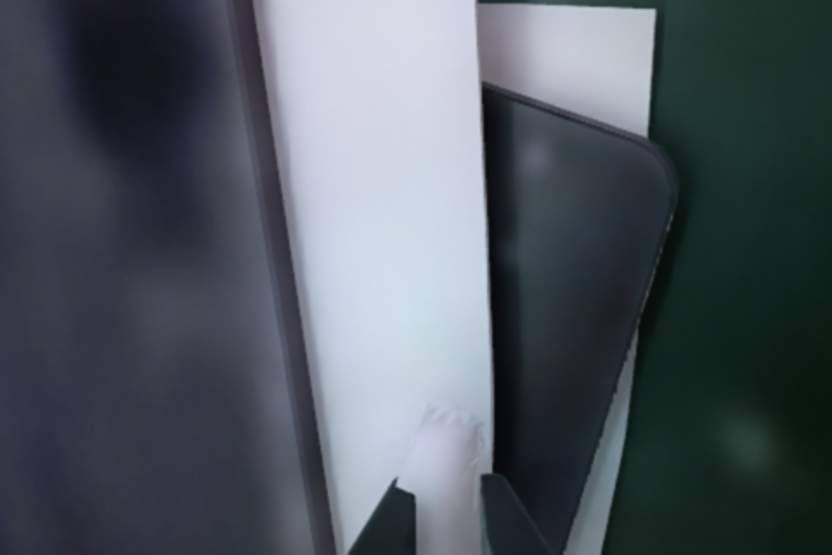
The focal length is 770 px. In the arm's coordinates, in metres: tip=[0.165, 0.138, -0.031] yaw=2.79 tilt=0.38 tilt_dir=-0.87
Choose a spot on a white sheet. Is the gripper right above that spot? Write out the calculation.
White sheet: at (522, 40)
Where the gripper would land: (469, 473)
Gap right in the picture ≈ 0.007 m
Gap up in the picture ≈ 0.063 m
Picture right, in the arm's axes = (cos(yaw), sin(yaw)) = (cos(2.79), sin(2.79)) = (-0.939, 0.344)
Picture up, in the arm's axes = (-sin(yaw), cos(yaw)) = (-0.344, -0.939)
Move = gap right * picture right + gap up * picture up = 0.007 * (-0.939, 0.344) + 0.063 * (-0.344, -0.939) = (-0.028, -0.057) m
Goal = tip + move = (0.165, 0.138) + (-0.028, -0.057) = (0.137, 0.081) m
Length of the move = sqrt((-0.028)^2 + (-0.057)^2) = 0.064 m
Lined up (within 0.02 m)? 0.064 >= 0.02, so no
